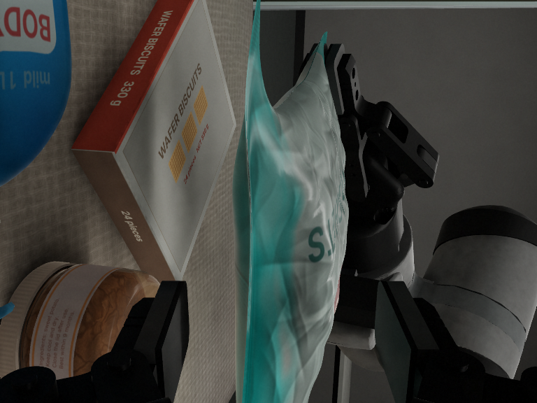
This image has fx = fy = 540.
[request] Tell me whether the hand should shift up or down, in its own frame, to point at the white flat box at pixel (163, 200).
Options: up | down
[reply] down
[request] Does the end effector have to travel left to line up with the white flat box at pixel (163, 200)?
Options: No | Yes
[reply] Yes
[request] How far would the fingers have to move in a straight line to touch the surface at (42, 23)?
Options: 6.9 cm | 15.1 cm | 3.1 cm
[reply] 15.1 cm
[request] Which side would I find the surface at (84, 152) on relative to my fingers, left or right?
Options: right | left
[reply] left
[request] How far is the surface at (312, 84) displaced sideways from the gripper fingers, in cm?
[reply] 1.7 cm right
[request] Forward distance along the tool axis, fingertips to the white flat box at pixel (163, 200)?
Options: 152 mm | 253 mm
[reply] 253 mm
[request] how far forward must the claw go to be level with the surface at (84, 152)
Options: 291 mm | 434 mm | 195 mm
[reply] 195 mm
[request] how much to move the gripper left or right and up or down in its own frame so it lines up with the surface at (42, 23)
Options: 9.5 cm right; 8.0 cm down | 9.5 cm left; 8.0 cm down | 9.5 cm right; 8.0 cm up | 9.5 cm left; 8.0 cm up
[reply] 9.5 cm left; 8.0 cm up
